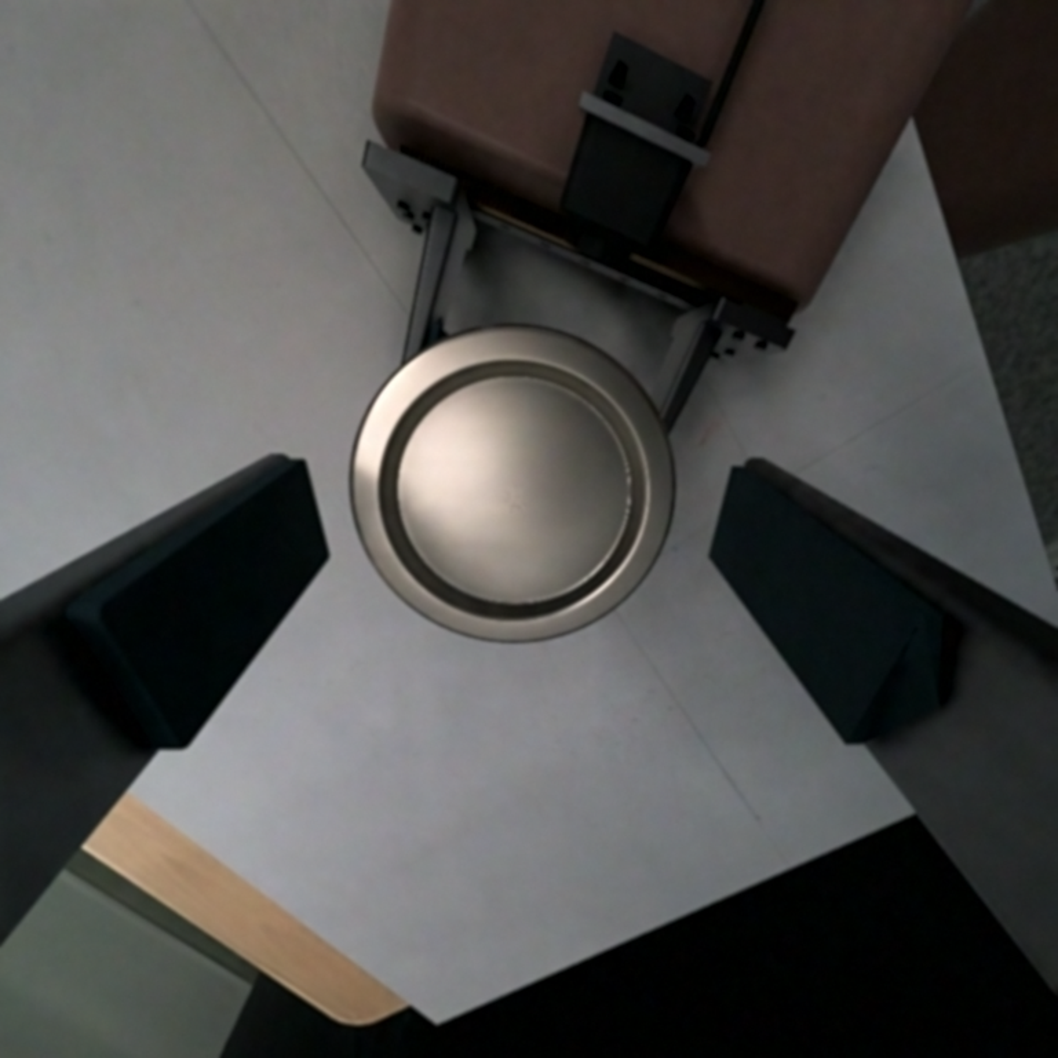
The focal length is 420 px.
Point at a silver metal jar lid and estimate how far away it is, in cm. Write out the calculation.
Location: (513, 543)
Opposite edges: (348, 483), (676, 483)
Apparent size = 676 - 348 = 328 px
True size ≈ 6.9 cm
Distance = focal length × true size / apparent size = 420 × 6.9 / 328 = 8.8 cm
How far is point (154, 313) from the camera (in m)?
0.171
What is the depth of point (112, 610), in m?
0.040
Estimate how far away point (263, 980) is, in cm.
84.5
